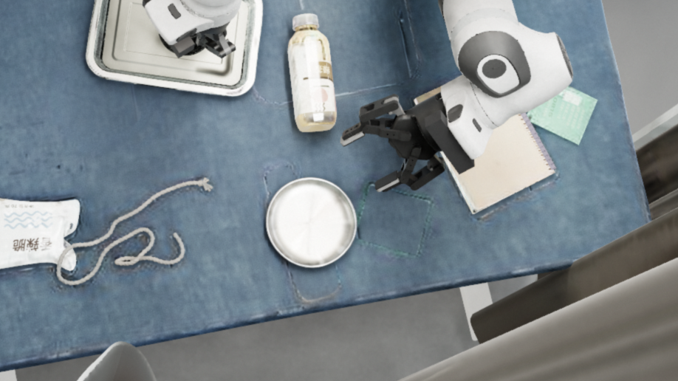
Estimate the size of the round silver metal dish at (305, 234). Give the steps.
True size ≈ 13.7 cm
Opposite edges: (291, 181), (331, 262)
Size in pixels = √((331 − 291)² + (262 − 181)²) = 90 px
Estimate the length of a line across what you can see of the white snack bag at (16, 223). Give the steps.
True size ≈ 9.6 cm
Opposite edges: (16, 200), (16, 266)
Size in pixels = 266 − 200 = 66 px
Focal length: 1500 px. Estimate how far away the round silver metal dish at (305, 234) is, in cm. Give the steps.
Distance = focal length × true size ÷ size in pixels = 1500 × 13.7 ÷ 90 = 228.3 cm
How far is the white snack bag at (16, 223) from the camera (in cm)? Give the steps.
Distance = focal length × true size ÷ size in pixels = 1500 × 9.6 ÷ 66 = 218.2 cm
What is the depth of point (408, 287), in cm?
226.8
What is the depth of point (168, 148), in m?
2.255
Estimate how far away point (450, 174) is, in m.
2.322
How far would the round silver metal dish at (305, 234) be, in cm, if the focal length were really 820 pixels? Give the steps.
Distance = focal length × true size ÷ size in pixels = 820 × 13.7 ÷ 90 = 124.8 cm
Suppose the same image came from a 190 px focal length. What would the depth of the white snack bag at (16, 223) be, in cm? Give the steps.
Distance = focal length × true size ÷ size in pixels = 190 × 9.6 ÷ 66 = 27.6 cm
